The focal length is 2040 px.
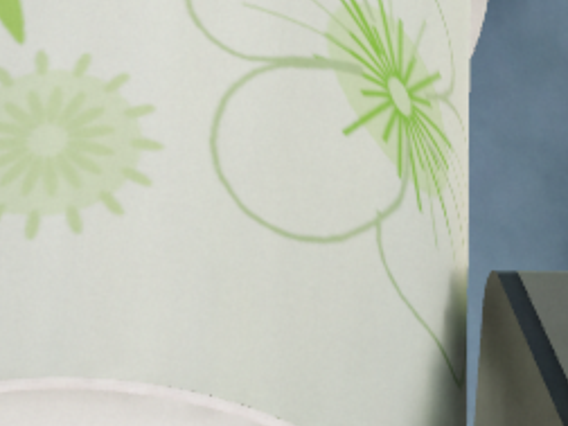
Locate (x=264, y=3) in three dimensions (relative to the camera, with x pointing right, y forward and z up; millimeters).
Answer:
(-1, 151, 16)

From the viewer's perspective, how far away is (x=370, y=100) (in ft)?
0.50

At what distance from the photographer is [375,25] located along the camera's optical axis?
159mm

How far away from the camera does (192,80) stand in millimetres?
142

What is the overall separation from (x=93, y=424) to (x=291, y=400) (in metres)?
0.01

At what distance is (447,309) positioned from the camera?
0.15 meters

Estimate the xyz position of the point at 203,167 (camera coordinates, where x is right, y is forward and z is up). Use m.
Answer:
(-0.005, 0.137, 0.003)

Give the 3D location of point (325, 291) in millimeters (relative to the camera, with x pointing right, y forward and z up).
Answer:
(3, 135, -5)

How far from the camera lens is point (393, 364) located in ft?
0.45

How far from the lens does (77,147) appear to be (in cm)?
13.6

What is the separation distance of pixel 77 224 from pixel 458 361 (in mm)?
34

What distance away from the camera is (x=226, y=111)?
0.14 m

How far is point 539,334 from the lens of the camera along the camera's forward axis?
14.1 cm

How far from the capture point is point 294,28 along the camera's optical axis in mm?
151
